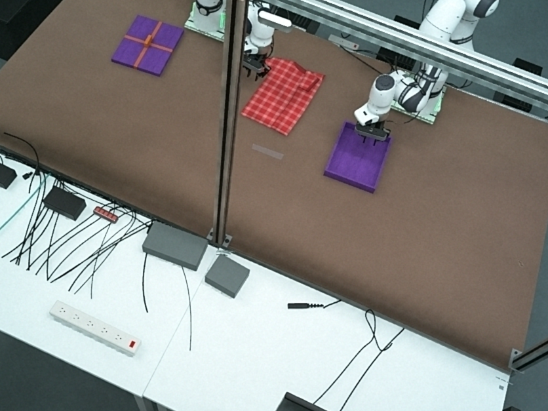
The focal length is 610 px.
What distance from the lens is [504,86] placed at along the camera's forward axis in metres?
1.236

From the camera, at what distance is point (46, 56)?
2.681 m

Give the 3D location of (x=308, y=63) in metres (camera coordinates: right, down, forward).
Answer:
(0.159, -0.656, 2.830)

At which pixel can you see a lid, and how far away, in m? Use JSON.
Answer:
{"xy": [151, 50], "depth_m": 2.736}

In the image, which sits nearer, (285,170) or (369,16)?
(369,16)

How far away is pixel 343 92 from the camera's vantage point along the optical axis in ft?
9.090

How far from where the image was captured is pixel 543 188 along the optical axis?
8.637 ft

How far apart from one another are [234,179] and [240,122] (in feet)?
0.953

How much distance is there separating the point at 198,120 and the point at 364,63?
33.33 inches

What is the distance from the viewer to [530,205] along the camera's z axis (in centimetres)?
258.2

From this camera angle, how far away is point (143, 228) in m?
2.326

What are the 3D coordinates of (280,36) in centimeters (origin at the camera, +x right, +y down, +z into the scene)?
(2.9, -80.3, 289.6)

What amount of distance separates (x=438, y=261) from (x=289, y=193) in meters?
0.646

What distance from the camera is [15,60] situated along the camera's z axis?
8.691 ft

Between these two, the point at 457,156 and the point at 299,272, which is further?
the point at 457,156

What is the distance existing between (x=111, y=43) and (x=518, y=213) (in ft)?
6.319

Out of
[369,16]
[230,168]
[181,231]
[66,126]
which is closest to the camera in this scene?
[369,16]

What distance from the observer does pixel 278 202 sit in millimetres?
2449
